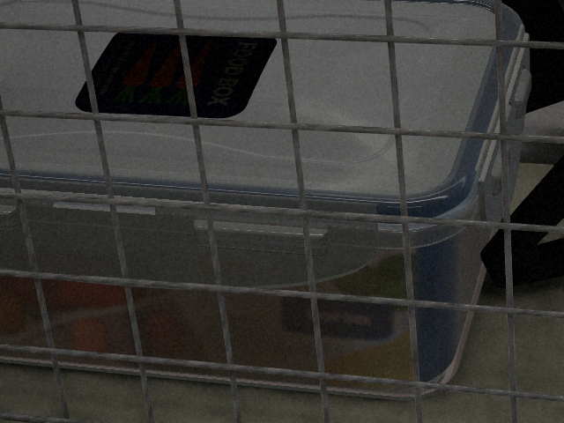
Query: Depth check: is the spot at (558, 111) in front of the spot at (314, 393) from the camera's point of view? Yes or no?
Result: no
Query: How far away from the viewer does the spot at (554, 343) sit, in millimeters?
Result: It's roughly 567 mm from the lens.
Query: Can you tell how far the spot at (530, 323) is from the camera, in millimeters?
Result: About 576 mm from the camera.
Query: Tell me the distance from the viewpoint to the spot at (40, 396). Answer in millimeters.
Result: Roughly 567 mm.
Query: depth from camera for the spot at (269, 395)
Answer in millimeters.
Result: Roughly 558 mm.
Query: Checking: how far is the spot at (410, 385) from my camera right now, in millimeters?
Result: It's roughly 515 mm from the lens.
